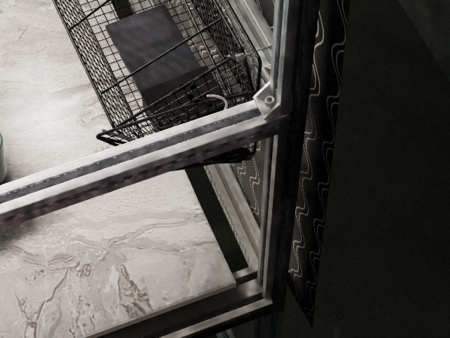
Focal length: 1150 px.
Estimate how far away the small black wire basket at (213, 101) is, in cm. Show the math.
Physical size ~ 15.4 cm
Edges: (100, 140), (247, 92)
Size in pixels = sqrt((247 - 100)**2 + (140 - 92)**2) = 155 px
Distance from the camera = focal length * physical size / size in pixels = 1150 * 15.4 / 155 = 114.3 cm
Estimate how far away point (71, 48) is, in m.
1.650
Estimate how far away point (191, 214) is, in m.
1.507
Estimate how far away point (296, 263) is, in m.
1.444
